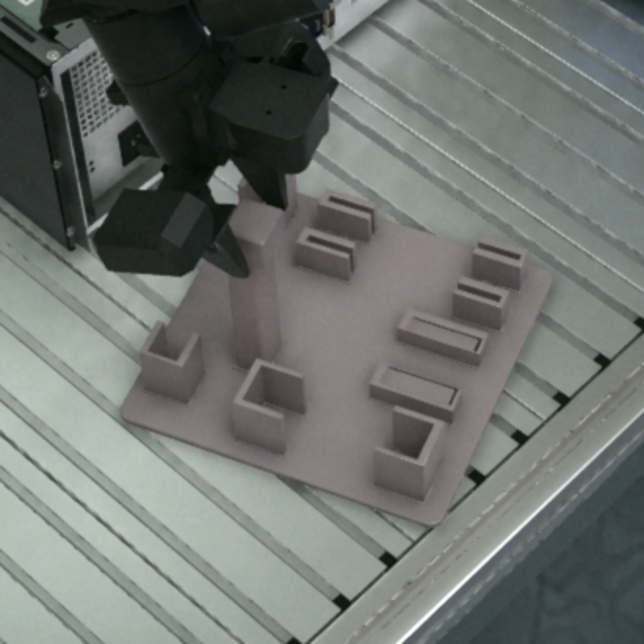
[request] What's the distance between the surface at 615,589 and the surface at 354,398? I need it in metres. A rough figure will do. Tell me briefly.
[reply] Just about 0.9 metres.
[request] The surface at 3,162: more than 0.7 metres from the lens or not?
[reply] yes
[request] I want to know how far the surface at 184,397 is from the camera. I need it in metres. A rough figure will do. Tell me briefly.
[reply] Depth: 1.4 metres.
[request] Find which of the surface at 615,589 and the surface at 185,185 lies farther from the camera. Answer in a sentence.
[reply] The surface at 615,589, it's more distant.
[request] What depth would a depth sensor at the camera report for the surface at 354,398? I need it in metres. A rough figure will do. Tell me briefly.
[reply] Approximately 1.4 metres.
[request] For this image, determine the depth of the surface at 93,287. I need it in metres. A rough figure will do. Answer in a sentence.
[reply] I'd estimate 1.5 metres.
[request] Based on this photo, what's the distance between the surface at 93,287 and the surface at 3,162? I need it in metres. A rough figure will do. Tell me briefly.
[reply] Estimated: 0.1 metres.
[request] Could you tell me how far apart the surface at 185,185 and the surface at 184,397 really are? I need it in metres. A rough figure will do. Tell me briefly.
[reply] Looks like 0.2 metres.
